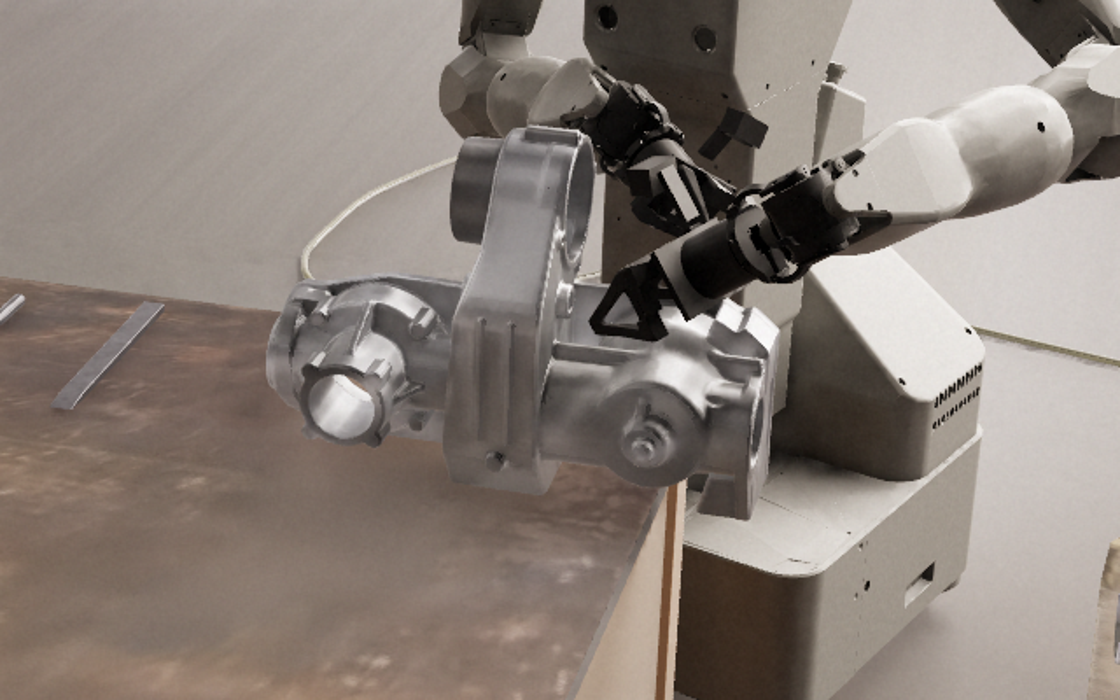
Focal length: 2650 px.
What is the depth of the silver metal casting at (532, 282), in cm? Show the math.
Actual size ≈ 33.6 cm
Edge pixels: (507, 489), (552, 127)
Size in pixels = sqrt((552 - 507)^2 + (489 - 127)^2) = 365 px
Depth = focal length * actual size / size in pixels = 2650 * 33.6 / 365 = 243.9 cm
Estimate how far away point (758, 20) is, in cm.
276.9
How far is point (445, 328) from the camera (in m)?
2.502
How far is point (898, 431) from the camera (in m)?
3.054
